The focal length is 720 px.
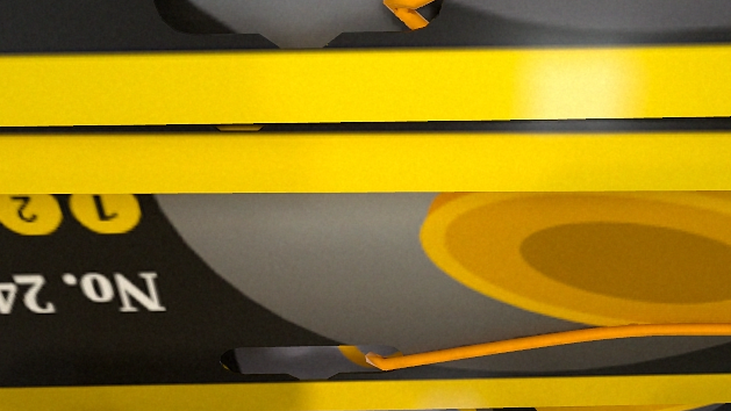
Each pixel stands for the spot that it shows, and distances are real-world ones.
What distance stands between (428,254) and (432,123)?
21 mm

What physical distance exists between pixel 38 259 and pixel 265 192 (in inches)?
1.29

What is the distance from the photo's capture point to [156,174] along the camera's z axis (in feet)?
0.262

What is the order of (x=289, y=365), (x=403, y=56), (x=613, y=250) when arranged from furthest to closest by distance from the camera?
(x=289, y=365)
(x=613, y=250)
(x=403, y=56)

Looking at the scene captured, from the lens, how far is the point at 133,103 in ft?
0.236

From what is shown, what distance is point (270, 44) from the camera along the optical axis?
6.9 cm

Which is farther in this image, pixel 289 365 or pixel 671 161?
pixel 289 365

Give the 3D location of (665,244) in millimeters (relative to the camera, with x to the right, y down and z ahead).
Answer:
(38, 5, 92)

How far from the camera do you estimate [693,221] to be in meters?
0.090

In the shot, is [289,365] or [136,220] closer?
[136,220]

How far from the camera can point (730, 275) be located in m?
0.096

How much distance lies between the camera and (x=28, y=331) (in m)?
0.099

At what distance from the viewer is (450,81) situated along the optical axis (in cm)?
7.2

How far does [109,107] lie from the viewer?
0.237 ft

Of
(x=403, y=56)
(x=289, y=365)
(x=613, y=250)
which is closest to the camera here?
(x=403, y=56)

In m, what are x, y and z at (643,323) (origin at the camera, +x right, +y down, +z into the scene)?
(0.039, 0.016, 0.101)

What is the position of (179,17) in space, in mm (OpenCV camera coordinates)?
(-18, -18, 70)

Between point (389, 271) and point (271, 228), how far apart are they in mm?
17

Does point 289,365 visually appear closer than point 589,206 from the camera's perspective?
No

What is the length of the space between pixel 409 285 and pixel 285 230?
1.9 centimetres

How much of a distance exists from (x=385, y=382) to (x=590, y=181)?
0.045 meters

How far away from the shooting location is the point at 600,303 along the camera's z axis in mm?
99

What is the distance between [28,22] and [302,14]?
0.085ft
